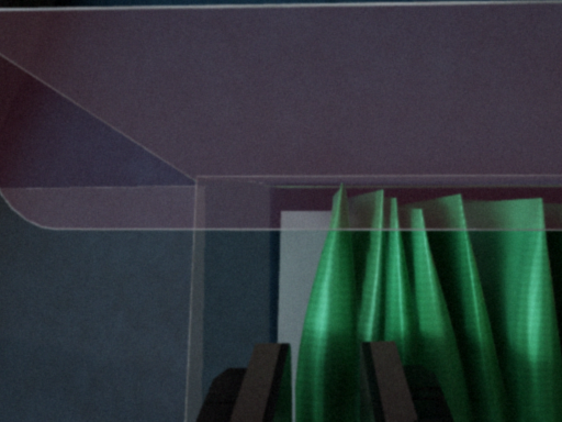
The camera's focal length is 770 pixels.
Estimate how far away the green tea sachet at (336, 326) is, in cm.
16.0
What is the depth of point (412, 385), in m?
0.140
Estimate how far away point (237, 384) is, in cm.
14.1
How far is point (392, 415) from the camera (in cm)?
12.0
